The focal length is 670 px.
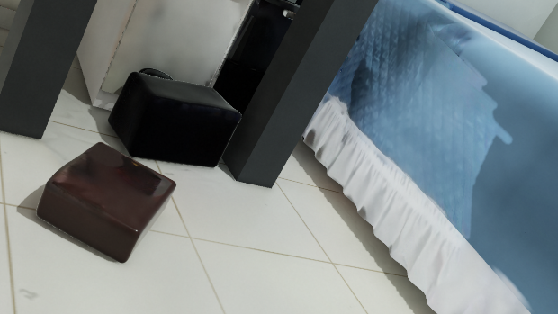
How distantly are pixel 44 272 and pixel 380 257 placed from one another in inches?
44.78

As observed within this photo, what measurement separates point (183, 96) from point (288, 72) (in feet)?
1.059

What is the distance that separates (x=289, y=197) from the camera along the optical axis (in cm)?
220.2

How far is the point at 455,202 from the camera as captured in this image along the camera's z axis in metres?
1.883

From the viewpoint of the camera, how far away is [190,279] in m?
1.526

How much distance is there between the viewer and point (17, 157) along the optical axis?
5.310ft

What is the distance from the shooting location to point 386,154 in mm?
2151

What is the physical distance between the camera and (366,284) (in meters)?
1.923

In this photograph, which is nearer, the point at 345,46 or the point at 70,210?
the point at 70,210

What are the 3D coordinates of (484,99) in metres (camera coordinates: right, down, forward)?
(0.566, -0.160, 1.884)

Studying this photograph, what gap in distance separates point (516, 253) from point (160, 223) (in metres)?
0.880

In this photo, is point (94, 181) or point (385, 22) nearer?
point (94, 181)

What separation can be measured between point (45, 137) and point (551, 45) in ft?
7.639

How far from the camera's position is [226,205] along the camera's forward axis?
6.350 ft

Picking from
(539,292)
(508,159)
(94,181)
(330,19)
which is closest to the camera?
(94,181)

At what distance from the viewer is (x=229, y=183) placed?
2.072m

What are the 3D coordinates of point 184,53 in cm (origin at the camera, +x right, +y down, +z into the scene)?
(-29.7, -32.7, 208.9)
